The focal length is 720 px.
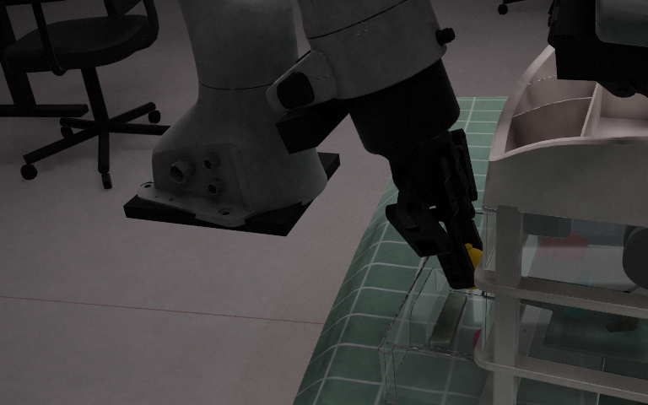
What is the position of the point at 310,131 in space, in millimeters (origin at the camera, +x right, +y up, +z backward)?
(-9, 51, -511)

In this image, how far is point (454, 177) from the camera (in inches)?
21.49

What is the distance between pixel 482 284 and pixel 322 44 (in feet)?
0.616

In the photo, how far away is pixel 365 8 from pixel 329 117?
0.103 metres

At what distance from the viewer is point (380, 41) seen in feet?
1.518

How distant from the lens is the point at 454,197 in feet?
1.731

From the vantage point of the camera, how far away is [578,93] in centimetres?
48.0

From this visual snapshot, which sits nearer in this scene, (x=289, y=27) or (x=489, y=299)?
(x=489, y=299)

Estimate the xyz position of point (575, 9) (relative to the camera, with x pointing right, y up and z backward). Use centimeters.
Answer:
(8.3, 6.4, -23.8)

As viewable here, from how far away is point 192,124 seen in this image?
780 mm

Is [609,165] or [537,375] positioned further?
[537,375]

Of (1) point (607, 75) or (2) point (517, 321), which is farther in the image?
(2) point (517, 321)

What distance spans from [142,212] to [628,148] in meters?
0.584

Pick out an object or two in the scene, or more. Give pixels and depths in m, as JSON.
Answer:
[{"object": "grey green block", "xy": [450, 315], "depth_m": 0.591}]

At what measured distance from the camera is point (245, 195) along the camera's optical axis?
766mm

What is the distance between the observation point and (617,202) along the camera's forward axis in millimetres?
375

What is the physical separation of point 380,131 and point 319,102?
1.94 inches

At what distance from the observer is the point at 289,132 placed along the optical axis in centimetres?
51.8
